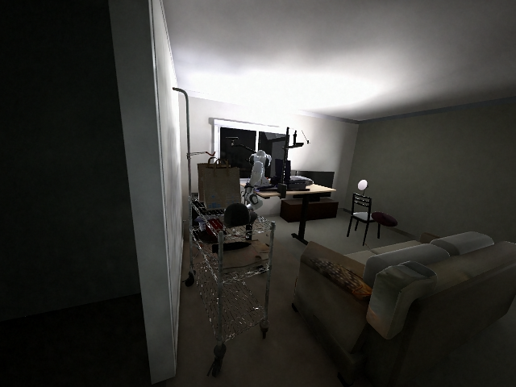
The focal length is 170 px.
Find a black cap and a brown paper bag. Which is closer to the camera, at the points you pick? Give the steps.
Black cap: pixel (233, 210), depth: about 107.3 cm
Brown paper bag: pixel (222, 184), depth: about 143.6 cm
Depths: 107.3 < 143.6
Closer: black cap
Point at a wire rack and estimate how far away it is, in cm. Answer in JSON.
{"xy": [217, 364], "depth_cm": 113.9}
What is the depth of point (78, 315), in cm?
150.7
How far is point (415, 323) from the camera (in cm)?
92.4
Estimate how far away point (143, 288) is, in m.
0.940
